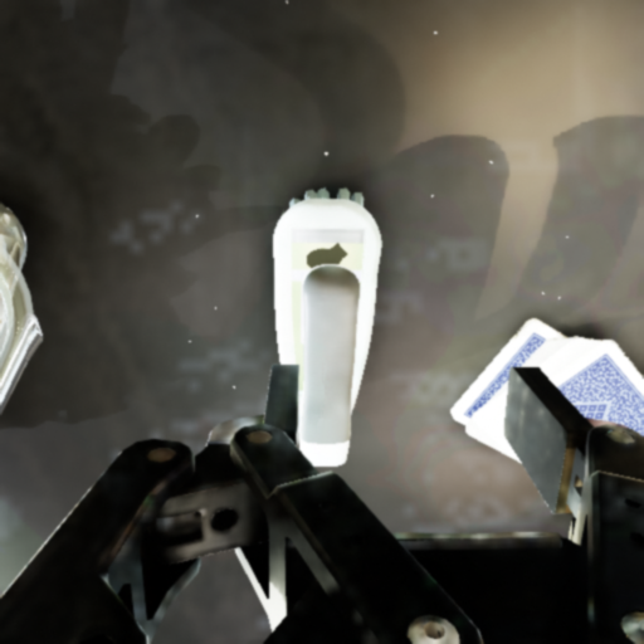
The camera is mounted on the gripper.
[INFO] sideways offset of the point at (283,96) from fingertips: Left 3.5 centimetres.
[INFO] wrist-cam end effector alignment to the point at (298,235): Left 3.0 centimetres, up 3.2 centimetres.
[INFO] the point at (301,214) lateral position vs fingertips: Left 2.9 centimetres.
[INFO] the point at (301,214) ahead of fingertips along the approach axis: 6.3 centimetres.
